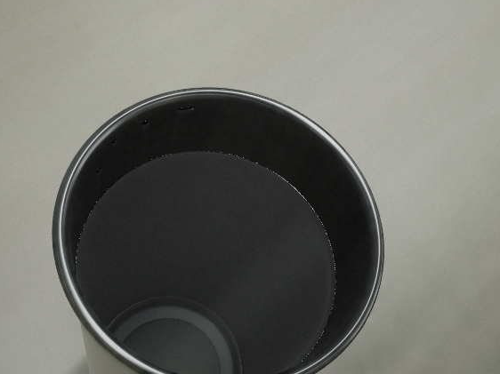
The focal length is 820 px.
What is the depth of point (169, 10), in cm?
44.7
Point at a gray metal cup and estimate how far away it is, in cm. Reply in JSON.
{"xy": [141, 245], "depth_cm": 24.6}
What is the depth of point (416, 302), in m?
0.387
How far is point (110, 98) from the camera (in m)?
0.409
